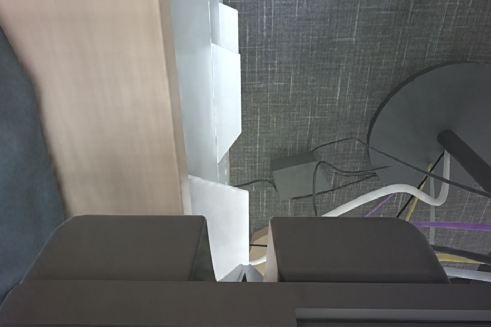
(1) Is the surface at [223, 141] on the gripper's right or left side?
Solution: left
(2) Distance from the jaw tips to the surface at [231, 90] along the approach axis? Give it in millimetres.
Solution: 202
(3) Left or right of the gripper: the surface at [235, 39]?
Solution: left
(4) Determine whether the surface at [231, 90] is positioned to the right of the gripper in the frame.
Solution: no
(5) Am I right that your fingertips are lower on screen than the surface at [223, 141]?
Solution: yes
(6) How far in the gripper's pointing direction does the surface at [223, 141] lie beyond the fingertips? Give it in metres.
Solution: 0.200
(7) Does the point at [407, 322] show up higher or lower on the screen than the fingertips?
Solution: lower
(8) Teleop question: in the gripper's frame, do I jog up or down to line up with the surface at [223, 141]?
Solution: down
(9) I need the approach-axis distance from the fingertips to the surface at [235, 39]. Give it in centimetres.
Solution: 39.3
